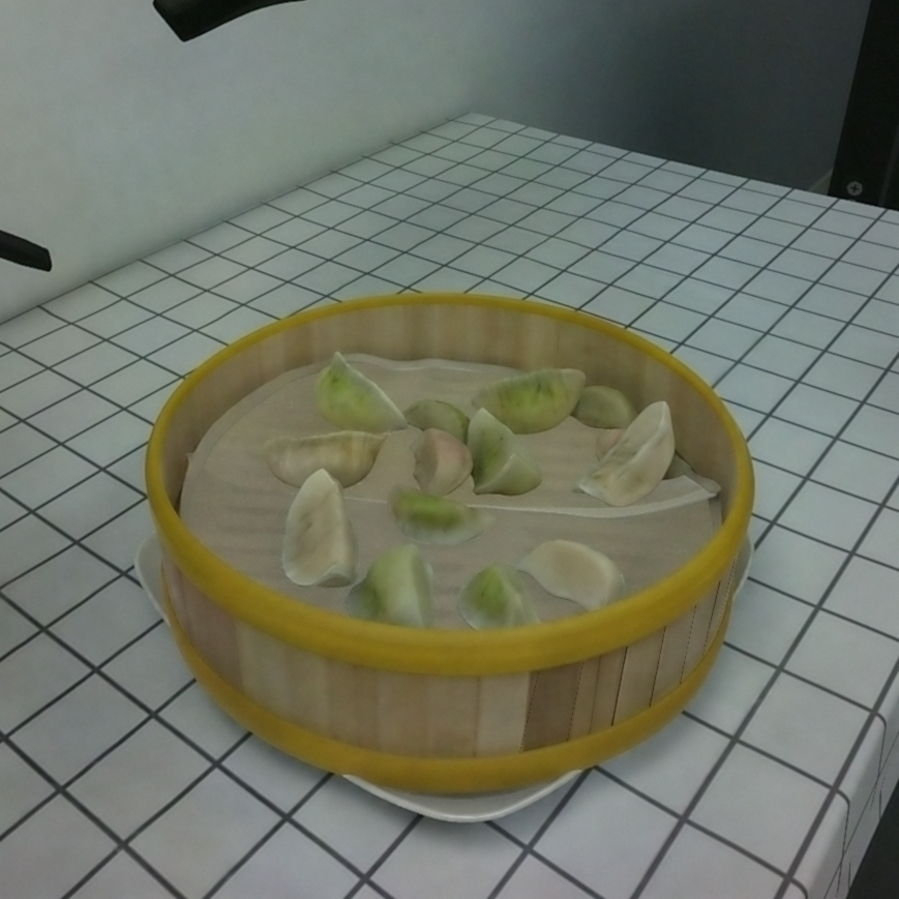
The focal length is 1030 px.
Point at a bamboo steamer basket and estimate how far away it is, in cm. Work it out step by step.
Location: (654, 651)
Opposite edges: (159, 542), (742, 542)
Apparent size = 742 - 159 = 583 px
Physical size ~ 21.8 cm
Depth = focal length * physical size / apparent size = 1030 * 21.8 / 583 = 38.5 cm
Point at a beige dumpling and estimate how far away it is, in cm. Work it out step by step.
Location: (326, 533)
Opposite edges: (285, 528), (354, 528)
Apparent size = 354 - 285 = 69 px
Physical size ~ 3.0 cm
Depth = focal length * physical size / apparent size = 1030 * 3.0 / 69 = 44.8 cm
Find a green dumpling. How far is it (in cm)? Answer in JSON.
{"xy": [512, 473], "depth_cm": 45.3}
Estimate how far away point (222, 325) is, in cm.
72.8
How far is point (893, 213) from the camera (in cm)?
86.3
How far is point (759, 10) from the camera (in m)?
1.73
